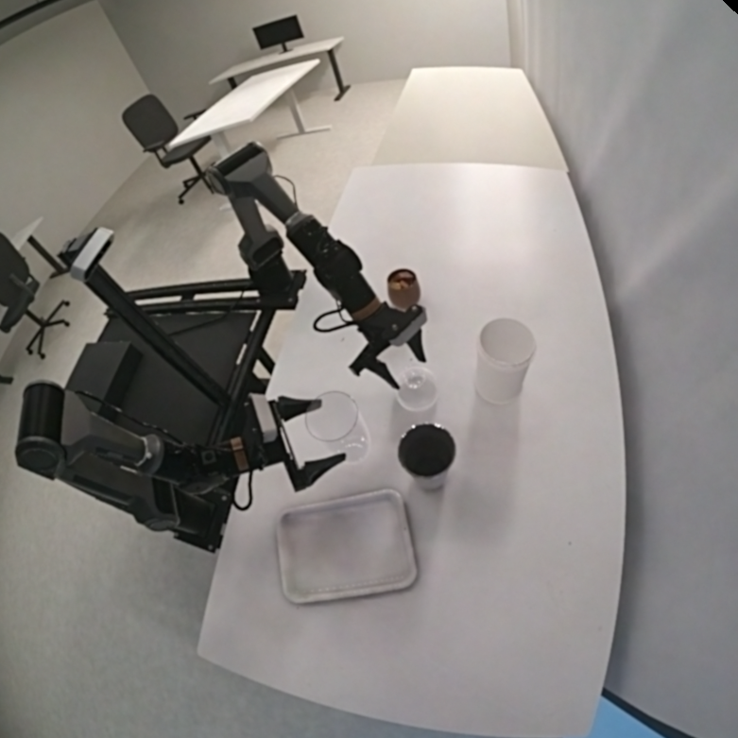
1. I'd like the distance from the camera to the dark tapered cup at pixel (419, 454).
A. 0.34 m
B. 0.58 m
B
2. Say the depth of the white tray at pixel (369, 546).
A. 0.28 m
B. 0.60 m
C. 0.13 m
B
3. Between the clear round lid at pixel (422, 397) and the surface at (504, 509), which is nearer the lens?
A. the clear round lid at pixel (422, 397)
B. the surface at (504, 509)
B
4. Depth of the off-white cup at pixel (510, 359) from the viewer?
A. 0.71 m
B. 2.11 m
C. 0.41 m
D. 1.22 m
A
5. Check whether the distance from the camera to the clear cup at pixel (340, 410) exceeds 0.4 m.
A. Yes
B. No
A
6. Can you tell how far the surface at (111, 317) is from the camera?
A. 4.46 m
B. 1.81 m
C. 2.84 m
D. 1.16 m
D
